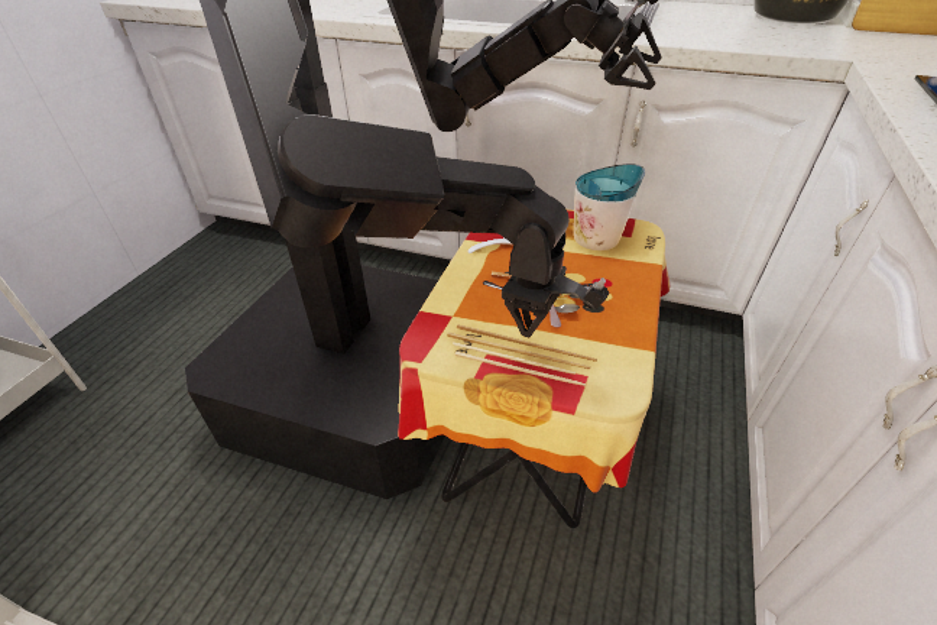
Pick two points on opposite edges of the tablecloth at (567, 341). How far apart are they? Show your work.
Physical size ≈ 41.6 cm
Edge pixels: (425, 302), (654, 366)
Size in pixels = √((654 - 425)² + (366 - 302)²) = 238 px
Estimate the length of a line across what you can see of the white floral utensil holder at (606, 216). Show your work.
Physical size ≈ 10.4 cm
Edge pixels: (574, 217), (625, 223)
Size in pixels = √((625 - 574)² + (223 - 217)²) = 51 px
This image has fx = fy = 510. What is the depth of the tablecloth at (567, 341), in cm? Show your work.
Depth = focal length · physical size / size in pixels = 510 · 41.6 / 238 = 89.1 cm
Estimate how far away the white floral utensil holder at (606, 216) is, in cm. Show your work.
Depth = focal length · physical size / size in pixels = 510 · 10.4 / 51 = 104.0 cm
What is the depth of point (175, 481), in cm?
130.3
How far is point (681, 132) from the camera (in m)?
1.331
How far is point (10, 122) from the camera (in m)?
1.455
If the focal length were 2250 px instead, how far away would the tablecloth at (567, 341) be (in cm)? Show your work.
Depth = focal length · physical size / size in pixels = 2250 · 41.6 / 238 = 393.3 cm
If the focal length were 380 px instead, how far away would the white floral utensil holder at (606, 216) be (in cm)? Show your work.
Depth = focal length · physical size / size in pixels = 380 · 10.4 / 51 = 77.5 cm
